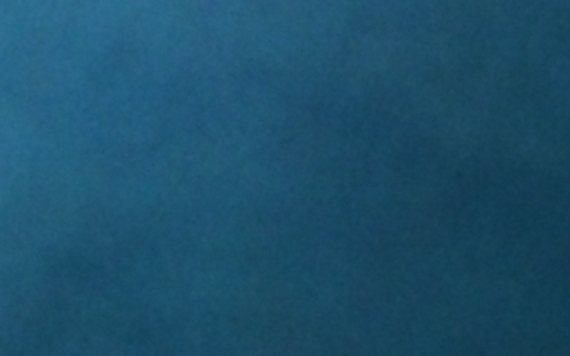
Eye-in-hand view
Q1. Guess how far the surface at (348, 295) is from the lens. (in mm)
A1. 245 millimetres

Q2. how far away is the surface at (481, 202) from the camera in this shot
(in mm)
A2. 248 millimetres

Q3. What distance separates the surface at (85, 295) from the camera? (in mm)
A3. 243 millimetres

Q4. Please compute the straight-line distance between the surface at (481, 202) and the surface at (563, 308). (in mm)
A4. 24 millimetres

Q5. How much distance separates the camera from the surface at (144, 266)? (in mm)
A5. 244 millimetres

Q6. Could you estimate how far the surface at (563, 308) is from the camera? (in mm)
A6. 247 millimetres

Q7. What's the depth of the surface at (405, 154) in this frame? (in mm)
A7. 249 millimetres

